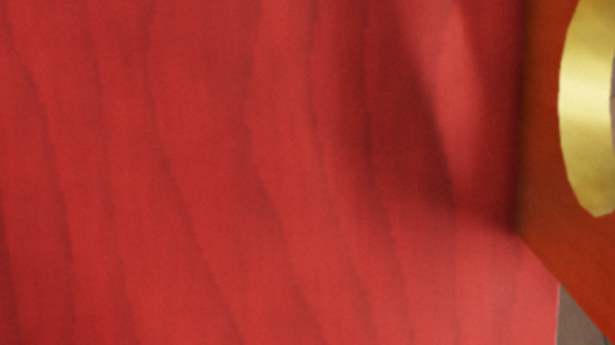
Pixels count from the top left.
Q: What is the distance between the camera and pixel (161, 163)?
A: approx. 6.0cm
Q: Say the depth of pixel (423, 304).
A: approx. 6.3cm
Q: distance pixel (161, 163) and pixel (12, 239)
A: approx. 1.3cm
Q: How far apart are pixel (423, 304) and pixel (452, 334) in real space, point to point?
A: approx. 0.3cm
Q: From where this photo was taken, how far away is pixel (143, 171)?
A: approx. 6.0cm
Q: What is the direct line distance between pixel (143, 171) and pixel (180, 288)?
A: approx. 0.9cm
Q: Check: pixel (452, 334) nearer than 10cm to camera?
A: yes
